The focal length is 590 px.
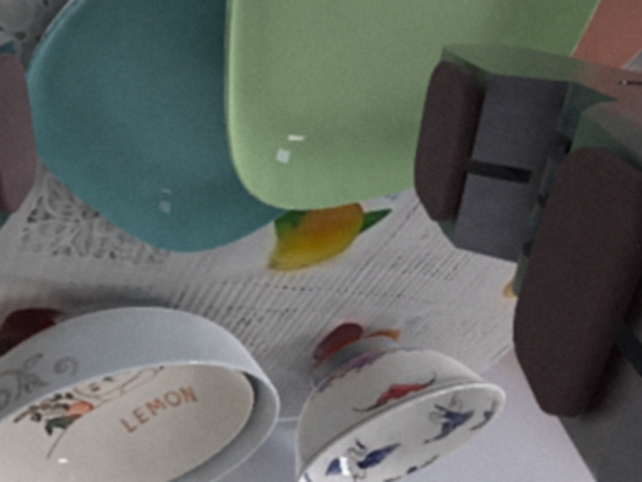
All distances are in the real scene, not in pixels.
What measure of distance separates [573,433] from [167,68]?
22.0 cm

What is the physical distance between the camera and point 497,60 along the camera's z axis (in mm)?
128

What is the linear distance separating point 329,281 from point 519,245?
12.10 inches

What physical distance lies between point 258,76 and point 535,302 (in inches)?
6.90

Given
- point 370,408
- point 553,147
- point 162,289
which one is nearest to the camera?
point 553,147

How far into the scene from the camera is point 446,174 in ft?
0.405

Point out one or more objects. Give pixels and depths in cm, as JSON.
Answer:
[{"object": "large white bowl", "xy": [132, 340], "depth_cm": 28.6}]

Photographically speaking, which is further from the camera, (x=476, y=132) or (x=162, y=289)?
(x=162, y=289)

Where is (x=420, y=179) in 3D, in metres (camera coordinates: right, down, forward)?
(0.022, -0.014, 0.144)

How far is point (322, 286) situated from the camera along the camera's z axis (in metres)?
0.424

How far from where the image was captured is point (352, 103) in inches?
10.45

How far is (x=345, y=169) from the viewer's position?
272 millimetres

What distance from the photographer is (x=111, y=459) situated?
1.333 feet

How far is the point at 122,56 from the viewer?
0.235 m

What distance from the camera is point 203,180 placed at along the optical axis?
0.299 metres

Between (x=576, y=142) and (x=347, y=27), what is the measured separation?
171 mm

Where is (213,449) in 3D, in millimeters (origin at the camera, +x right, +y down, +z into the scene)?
(-78, 151, 410)

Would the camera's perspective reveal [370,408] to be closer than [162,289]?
No
